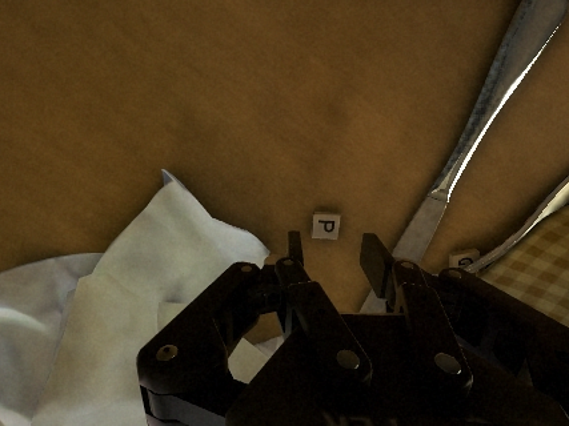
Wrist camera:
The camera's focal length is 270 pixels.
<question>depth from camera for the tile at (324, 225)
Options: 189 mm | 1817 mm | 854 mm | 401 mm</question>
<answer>189 mm</answer>
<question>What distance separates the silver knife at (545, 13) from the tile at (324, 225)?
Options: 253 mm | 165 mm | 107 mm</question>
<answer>165 mm</answer>
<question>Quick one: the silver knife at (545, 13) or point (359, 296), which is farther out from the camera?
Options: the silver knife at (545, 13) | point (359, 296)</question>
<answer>point (359, 296)</answer>
